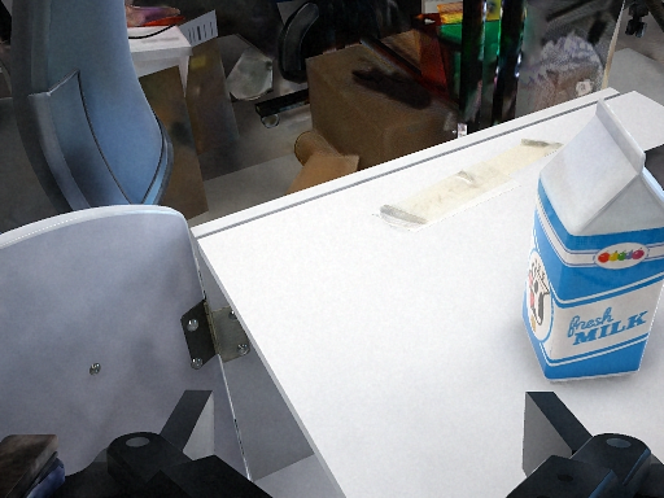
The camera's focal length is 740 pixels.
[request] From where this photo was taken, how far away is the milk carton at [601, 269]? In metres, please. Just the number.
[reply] 0.260
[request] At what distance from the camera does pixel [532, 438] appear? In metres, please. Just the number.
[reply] 0.181
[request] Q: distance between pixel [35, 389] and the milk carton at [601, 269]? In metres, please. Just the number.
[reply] 0.262
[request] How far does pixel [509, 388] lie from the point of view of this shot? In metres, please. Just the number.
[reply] 0.299
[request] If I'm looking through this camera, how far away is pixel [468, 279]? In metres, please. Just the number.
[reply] 0.351
